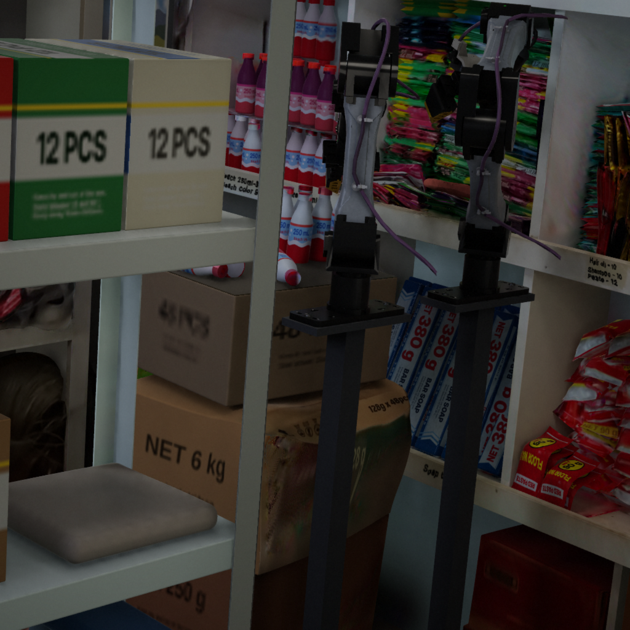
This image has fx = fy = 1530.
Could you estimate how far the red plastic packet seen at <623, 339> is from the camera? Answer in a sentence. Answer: The distance from the camera to the red plastic packet seen at <623, 339> is 9.5 feet.
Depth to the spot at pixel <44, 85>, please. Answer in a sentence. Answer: The range from the camera to the spot at pixel <44, 85> is 5.2 feet.
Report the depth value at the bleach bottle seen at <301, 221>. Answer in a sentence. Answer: The picture puts the bleach bottle seen at <301, 221> at a depth of 9.3 feet.
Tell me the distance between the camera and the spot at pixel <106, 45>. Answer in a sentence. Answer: The range from the camera to the spot at pixel <106, 45> is 5.9 feet.
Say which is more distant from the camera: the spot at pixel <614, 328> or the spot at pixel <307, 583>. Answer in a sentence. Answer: Comparing how far the spot at pixel <614, 328> and the spot at pixel <307, 583> are from the camera, the farther is the spot at pixel <614, 328>.
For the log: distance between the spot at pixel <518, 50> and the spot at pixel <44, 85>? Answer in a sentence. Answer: Measured in 3D, the distance from the spot at pixel <518, 50> to the spot at pixel <44, 85> is 3.7 feet.
